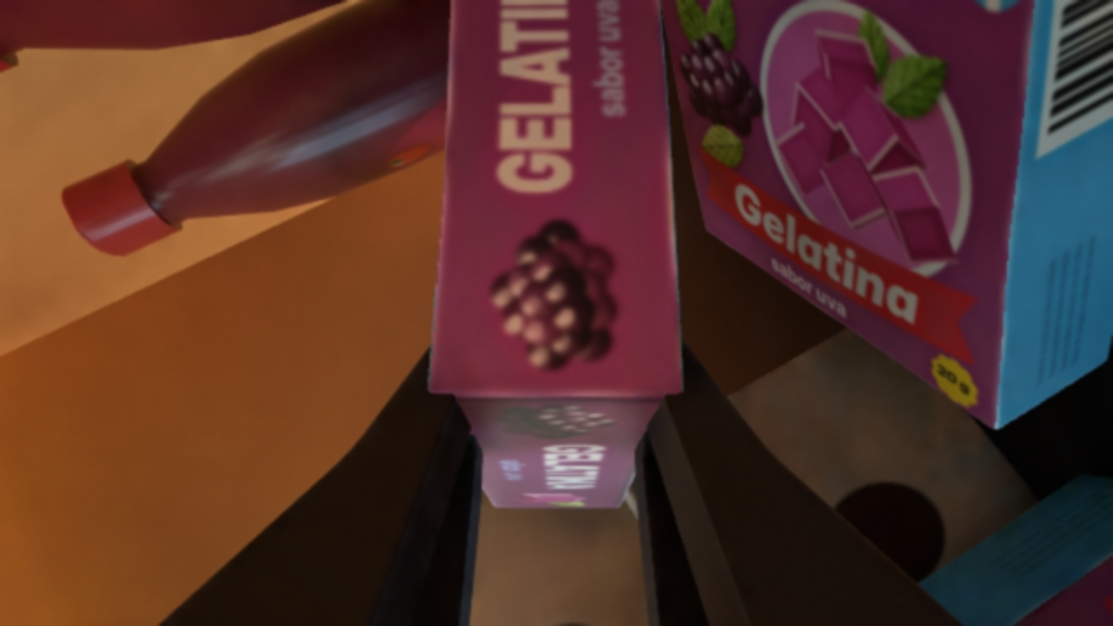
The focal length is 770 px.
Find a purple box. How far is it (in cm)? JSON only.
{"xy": [588, 329], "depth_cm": 7.9}
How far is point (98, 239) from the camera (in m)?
0.216
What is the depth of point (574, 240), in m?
0.083
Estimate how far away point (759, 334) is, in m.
0.269
